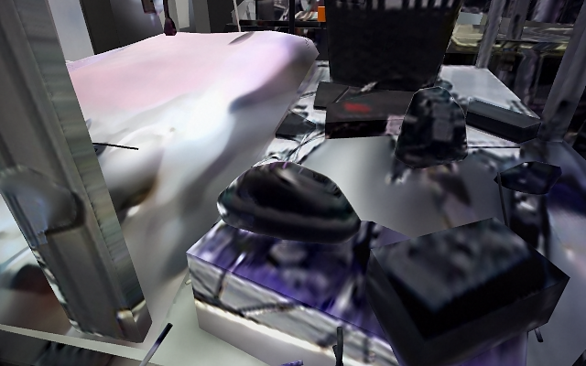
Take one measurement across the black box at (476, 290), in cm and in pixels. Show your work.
Actual size ≈ 13.9 cm
Edge pixels: (376, 317), (560, 269)
Apparent size = √((560 − 376)² + (317 − 269)²) = 190 px
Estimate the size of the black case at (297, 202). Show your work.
Actual size ≈ 12.3 cm
Edge pixels: (226, 187), (358, 216)
Apparent size = √((358 − 226)² + (216 − 187)²) = 135 px
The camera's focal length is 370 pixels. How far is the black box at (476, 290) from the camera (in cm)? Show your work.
Depth = focal length × actual size ÷ apparent size = 370 × 13.9 ÷ 190 = 27.1 cm
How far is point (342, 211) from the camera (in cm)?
31.2
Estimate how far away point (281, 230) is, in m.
0.33
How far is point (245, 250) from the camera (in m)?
0.35
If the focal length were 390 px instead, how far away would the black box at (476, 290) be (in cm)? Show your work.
Depth = focal length × actual size ÷ apparent size = 390 × 13.9 ÷ 190 = 28.5 cm
